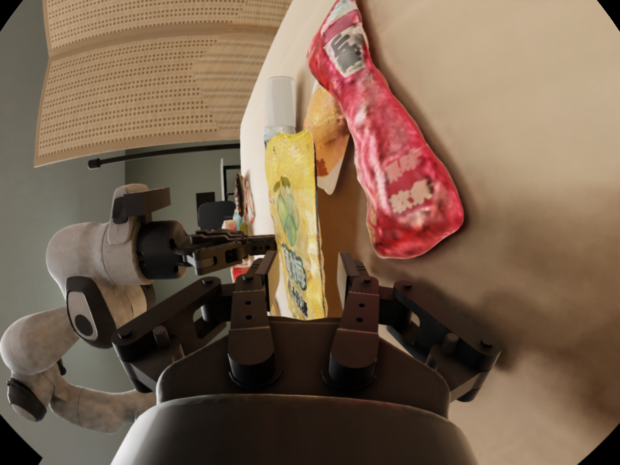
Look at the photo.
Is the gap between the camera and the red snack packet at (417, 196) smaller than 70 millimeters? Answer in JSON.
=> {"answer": false}
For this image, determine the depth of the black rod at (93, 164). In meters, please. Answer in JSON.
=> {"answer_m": 0.68}
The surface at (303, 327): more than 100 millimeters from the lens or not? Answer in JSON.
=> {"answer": false}
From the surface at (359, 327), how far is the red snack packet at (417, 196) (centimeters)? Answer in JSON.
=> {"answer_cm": 6}
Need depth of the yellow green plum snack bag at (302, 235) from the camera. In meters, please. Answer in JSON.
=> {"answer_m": 0.18}
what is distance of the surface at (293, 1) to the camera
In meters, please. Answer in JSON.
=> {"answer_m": 0.24}
